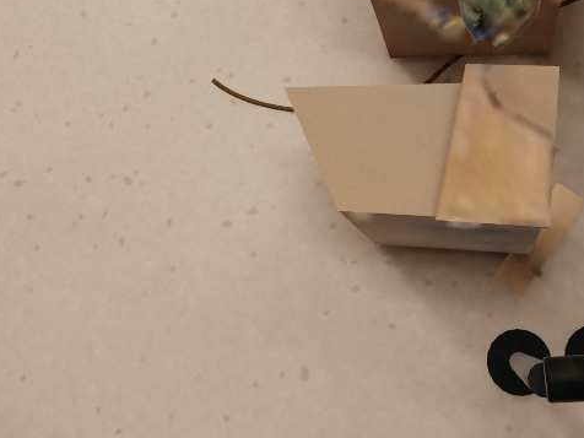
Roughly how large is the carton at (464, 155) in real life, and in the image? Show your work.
Actual span ~ 24.4 cm
Edge pixels: (310, 148), (553, 160)
Span in the image = sqrt((553 - 310)**2 + (160 - 148)**2) = 243 px
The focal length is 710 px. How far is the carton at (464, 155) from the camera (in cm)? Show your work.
Depth = focal length * actual span / span in the image = 710 * 24.4 / 243 = 71.3 cm
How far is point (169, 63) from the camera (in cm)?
107.0
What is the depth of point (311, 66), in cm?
103.8
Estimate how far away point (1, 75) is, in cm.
110.3
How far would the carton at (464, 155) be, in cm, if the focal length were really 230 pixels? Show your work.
Depth = focal length * actual span / span in the image = 230 * 24.4 / 243 = 23.1 cm
